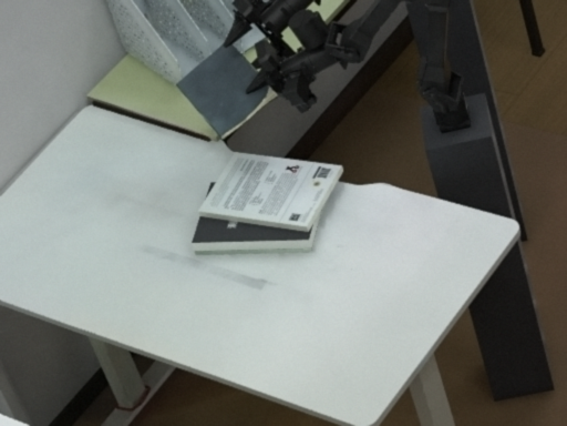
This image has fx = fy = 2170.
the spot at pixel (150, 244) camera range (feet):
15
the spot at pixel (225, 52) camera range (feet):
15
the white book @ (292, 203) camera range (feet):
15
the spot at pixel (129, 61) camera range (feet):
17
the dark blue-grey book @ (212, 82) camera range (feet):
15
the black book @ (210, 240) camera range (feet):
15
